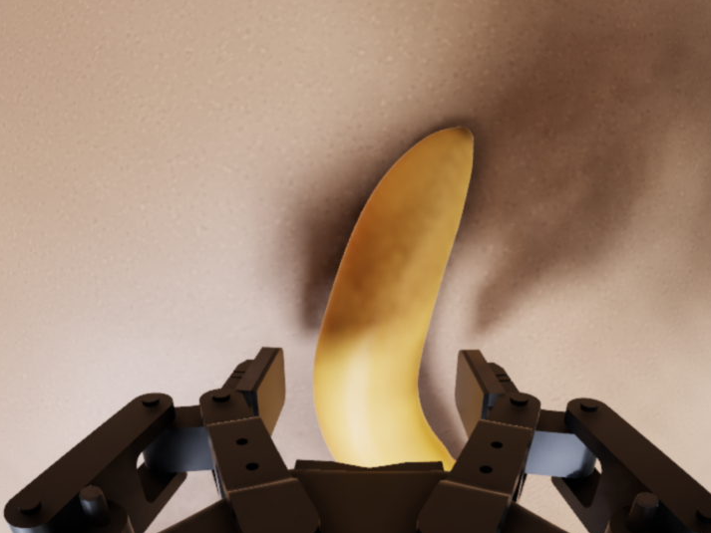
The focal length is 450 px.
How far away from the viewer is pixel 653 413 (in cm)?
18.3

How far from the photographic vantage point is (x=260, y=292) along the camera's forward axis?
0.582 ft

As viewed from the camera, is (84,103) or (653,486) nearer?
(653,486)

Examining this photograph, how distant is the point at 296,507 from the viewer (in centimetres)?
6.1

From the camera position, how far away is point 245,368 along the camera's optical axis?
5.61 inches

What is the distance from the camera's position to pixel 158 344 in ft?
0.603

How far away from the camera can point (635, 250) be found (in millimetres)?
169

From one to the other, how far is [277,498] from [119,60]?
18.3 centimetres

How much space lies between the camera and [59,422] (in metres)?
0.196

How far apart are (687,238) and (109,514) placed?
0.232m

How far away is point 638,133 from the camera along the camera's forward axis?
0.521ft

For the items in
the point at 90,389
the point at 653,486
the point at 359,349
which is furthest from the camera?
the point at 90,389

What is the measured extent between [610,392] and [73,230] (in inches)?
10.23

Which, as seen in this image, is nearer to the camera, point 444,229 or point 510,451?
point 510,451

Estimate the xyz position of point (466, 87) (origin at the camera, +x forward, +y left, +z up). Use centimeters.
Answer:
(15.9, -4.2, 6.9)

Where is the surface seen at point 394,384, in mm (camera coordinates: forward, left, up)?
(149, -13, -40)

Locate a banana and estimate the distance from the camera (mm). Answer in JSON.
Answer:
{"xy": [381, 380], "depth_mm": 147}

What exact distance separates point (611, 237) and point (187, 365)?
7.55 inches
